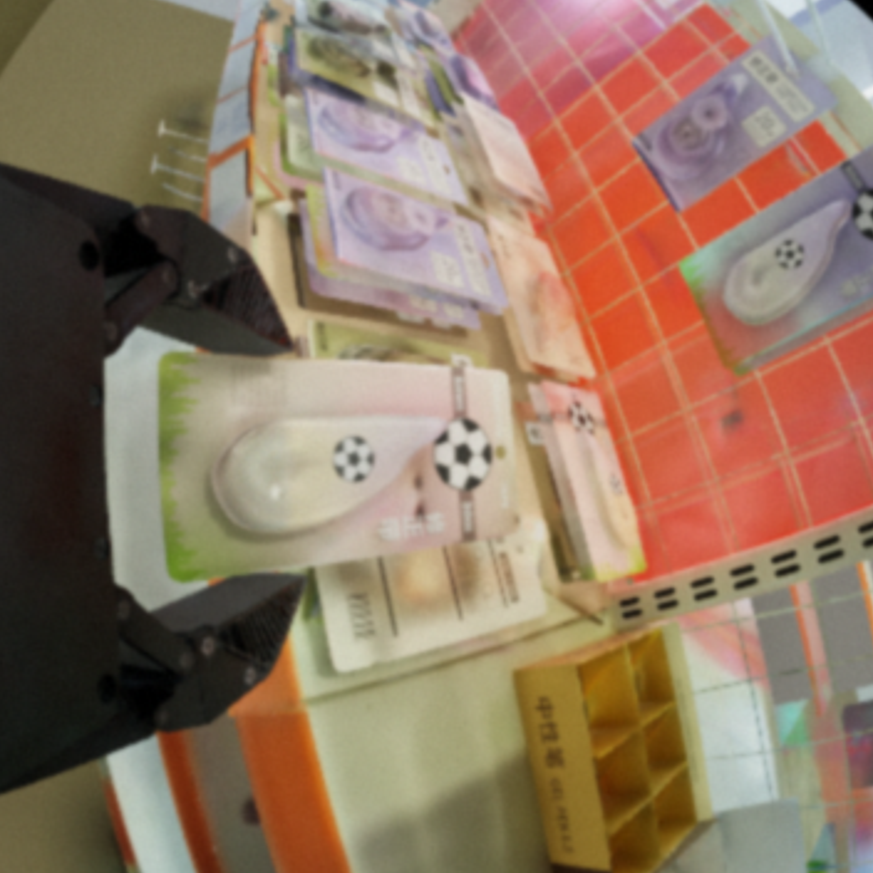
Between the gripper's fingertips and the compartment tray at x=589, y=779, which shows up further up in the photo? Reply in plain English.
The gripper's fingertips are further up in the photo.
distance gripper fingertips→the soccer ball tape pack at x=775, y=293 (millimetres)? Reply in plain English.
From the fingertips, the distance to the soccer ball tape pack at x=775, y=293 comes to 269 mm.
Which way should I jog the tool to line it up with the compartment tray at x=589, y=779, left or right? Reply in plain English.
The compartment tray at x=589, y=779 lies to the gripper's right.
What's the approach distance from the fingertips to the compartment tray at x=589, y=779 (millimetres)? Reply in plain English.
Ignoring sideways offset, the compartment tray at x=589, y=779 is ahead of the fingertips along the gripper's axis by 88 mm.
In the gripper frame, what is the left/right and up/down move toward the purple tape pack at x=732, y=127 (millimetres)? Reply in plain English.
You point straight at the purple tape pack at x=732, y=127 after moving 251 mm to the right and 234 mm up.
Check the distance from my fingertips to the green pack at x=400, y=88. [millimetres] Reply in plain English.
From the end effector fingertips to the green pack at x=400, y=88 it is 423 mm.
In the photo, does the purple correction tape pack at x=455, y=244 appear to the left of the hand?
no
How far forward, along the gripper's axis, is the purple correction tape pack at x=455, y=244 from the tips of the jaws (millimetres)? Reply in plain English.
The axial distance from the jaws to the purple correction tape pack at x=455, y=244 is 185 mm.
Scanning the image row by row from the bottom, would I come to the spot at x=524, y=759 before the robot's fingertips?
Yes.
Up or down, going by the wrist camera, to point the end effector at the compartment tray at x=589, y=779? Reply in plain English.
In the camera picture, the jaws need to travel toward the compartment tray at x=589, y=779 by going down.
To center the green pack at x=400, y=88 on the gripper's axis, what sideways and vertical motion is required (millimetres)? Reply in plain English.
The in-plane displacement from the gripper axis to the green pack at x=400, y=88 amounts to 12 mm to the left and 354 mm up.
